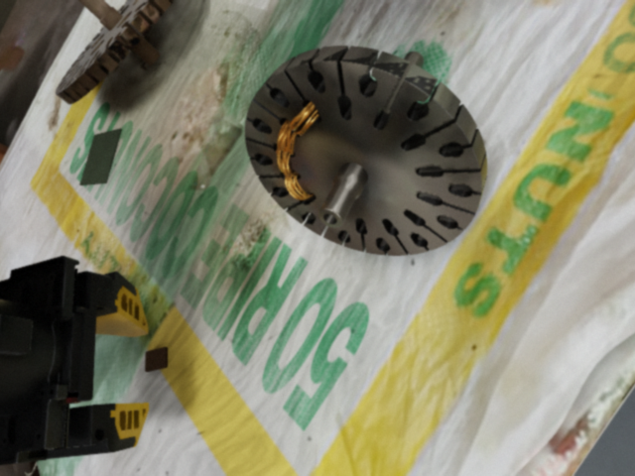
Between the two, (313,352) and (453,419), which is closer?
(453,419)

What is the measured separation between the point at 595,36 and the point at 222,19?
12.16 inches

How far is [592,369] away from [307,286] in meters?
0.166

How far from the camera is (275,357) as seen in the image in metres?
0.328

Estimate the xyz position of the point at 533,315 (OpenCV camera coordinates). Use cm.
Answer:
(10.7, 3.8, 25.0)

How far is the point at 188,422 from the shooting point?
356 millimetres

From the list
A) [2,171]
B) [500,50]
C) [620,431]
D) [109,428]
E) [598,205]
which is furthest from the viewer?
[2,171]

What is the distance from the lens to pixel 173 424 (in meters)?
0.364

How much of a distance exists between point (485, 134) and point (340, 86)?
4.29 inches

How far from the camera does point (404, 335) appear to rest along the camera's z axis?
0.283 m

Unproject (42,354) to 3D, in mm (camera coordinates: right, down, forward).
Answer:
(-135, 57, 243)

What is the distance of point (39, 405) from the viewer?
0.248 m

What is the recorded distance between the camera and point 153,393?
0.383m

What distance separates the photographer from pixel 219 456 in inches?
13.13

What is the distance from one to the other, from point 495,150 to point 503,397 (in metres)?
0.131

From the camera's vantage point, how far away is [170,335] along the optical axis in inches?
15.27

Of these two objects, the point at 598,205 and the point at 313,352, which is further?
the point at 313,352
